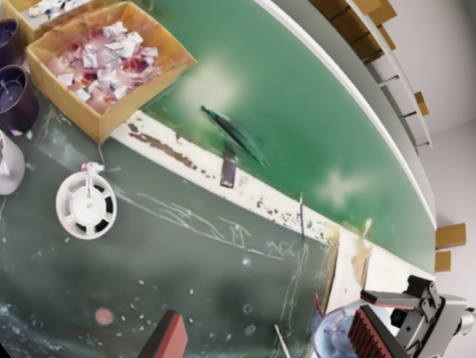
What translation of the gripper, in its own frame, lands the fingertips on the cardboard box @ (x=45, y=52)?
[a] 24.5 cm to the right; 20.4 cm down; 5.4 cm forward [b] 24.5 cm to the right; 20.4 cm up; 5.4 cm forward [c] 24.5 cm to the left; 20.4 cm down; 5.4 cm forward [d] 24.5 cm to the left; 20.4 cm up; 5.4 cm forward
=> [d]
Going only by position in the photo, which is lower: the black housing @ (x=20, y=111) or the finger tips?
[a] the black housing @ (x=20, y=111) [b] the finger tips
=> [b]
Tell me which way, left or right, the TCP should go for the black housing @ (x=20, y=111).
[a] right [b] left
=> [b]
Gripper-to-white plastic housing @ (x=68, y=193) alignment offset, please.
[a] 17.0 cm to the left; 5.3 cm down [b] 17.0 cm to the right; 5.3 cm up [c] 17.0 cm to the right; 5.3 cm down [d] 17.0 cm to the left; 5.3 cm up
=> [d]
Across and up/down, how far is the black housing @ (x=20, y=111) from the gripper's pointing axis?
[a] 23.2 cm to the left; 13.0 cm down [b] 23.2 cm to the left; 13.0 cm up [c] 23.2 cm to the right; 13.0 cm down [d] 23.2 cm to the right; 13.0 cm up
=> [b]
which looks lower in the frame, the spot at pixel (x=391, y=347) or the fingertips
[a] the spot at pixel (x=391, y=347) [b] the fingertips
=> [a]
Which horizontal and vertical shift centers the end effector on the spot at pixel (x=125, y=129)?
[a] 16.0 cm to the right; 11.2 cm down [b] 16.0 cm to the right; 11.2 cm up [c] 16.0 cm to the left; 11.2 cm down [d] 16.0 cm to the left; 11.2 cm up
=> [d]
